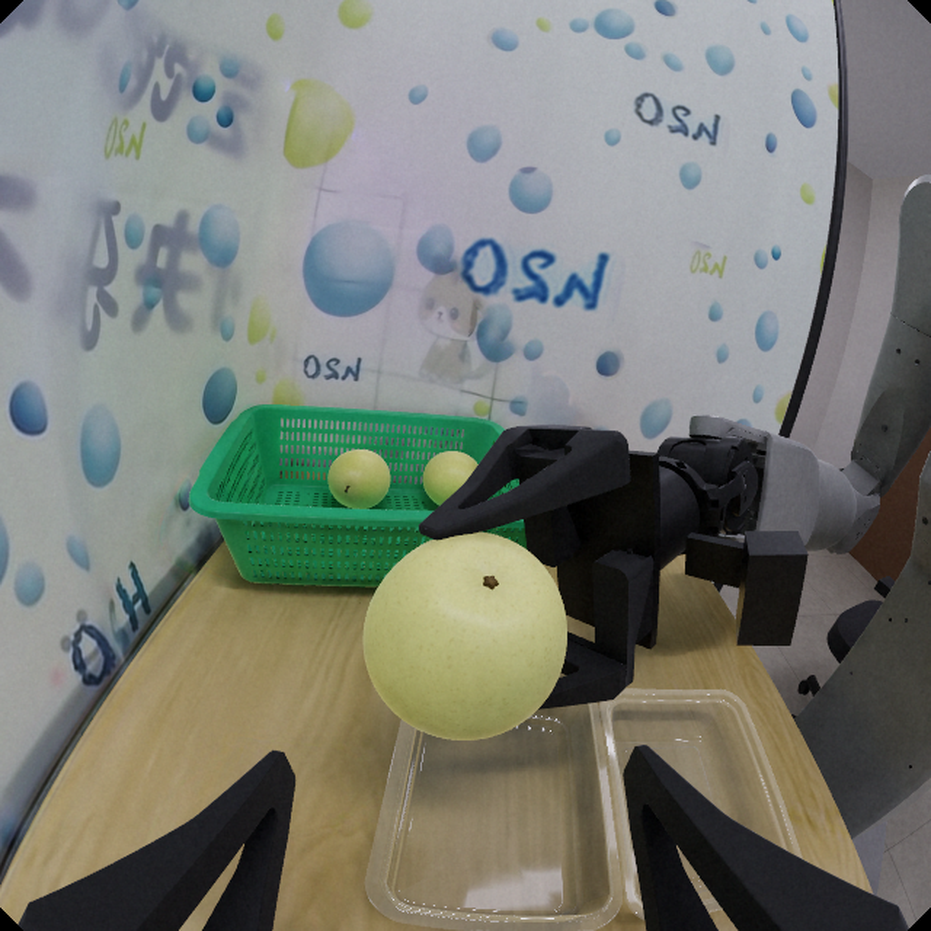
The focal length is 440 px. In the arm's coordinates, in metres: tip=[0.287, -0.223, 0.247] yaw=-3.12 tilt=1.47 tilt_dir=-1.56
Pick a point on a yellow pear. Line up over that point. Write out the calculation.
Yellow pear: pixel (453, 613)
Spot straight below the gripper: (408, 894)
Error right in the image: about -0.004 m
Error up in the image: about 0.042 m
Image right, in the arm's axes = (cos(yaw), sin(yaw)) = (cos(-3.12), sin(-3.12)) = (-1.000, -0.022)
Image up, in the arm's axes = (-sin(yaw), cos(yaw)) = (0.022, -1.000)
Move = error right * image right + error up * image up = -0.004 * (-1.000, -0.022) + 0.042 * (0.022, -1.000) = (0.005, -0.042) m
New position = tip + move = (0.287, -0.223) + (0.005, -0.042) = (0.292, -0.265) m
Distance to move = sqrt(0.005^2 + (-0.042)^2) = 0.042 m
Already lined up (within 0.02 m)? 0.042 >= 0.02, so no
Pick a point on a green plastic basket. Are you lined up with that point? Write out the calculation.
Green plastic basket: pixel (272, 509)
Spot straight below the gripper: (408, 894)
Error right in the image: about -0.137 m
Error up in the image: about 0.227 m
Image right, in the arm's axes = (cos(yaw), sin(yaw)) = (cos(-3.12), sin(-3.12)) = (-1.000, -0.022)
Image up, in the arm's axes = (-sin(yaw), cos(yaw)) = (0.022, -1.000)
Move = error right * image right + error up * image up = -0.137 * (-1.000, -0.022) + 0.227 * (0.022, -1.000) = (0.142, -0.224) m
New position = tip + move = (0.287, -0.223) + (0.142, -0.224) = (0.429, -0.447) m
Distance to move = sqrt(0.142^2 + (-0.224)^2) = 0.265 m
Lined up (within 0.02 m)? 0.265 >= 0.02, so no
